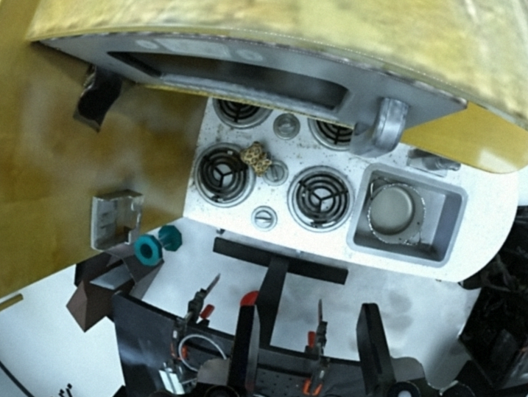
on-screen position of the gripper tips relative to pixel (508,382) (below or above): above
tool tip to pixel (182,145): 17.5 in
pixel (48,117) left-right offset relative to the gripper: left: 9.2 in
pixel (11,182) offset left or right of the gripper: left: 9.9 in
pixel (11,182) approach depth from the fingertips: 2.0 in
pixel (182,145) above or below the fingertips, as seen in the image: above
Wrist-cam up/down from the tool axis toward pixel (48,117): up
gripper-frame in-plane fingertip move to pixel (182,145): left: 8.7 in / down: 2.5 in
